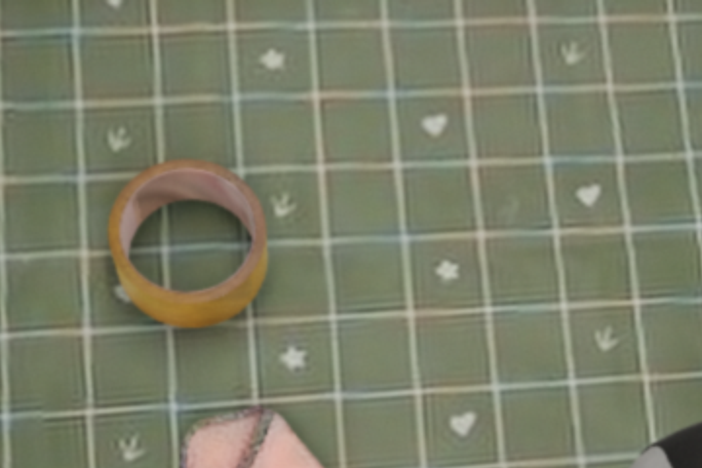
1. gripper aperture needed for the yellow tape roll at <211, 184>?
3.6 inches
